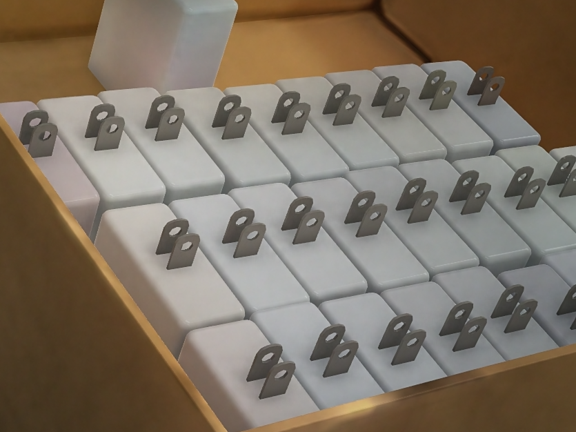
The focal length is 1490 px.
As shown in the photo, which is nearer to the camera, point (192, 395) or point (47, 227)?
point (192, 395)

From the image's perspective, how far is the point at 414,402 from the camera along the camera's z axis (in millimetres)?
377

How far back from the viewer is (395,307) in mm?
449

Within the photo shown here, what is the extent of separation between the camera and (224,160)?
0.483 m

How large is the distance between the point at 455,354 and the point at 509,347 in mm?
20

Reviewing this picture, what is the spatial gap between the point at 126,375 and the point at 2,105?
0.134 meters

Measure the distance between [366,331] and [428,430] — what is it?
0.052 meters

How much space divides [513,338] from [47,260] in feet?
0.480

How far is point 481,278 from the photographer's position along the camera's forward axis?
0.474 metres

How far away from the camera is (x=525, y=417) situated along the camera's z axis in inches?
16.38

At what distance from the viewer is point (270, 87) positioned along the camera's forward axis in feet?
1.730

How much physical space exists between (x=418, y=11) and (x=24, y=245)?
0.348 m

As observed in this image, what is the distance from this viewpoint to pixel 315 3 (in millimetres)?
705

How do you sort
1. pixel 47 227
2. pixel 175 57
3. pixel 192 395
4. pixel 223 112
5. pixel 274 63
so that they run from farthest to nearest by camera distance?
pixel 274 63 > pixel 175 57 > pixel 223 112 > pixel 47 227 > pixel 192 395

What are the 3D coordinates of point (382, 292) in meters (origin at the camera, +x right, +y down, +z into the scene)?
(0.029, 0.023, 0.454)

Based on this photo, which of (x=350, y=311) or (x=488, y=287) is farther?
(x=488, y=287)

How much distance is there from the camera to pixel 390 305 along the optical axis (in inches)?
17.72

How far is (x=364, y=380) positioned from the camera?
418 mm

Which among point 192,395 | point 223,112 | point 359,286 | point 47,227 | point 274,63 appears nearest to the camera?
point 192,395

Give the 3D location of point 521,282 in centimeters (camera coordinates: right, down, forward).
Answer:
(7.4, 2.1, 47.9)

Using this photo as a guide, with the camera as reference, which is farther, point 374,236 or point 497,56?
point 497,56

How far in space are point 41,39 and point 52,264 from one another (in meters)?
0.247

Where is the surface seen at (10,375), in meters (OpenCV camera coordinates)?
(-0.079, 0.045, 0.420)
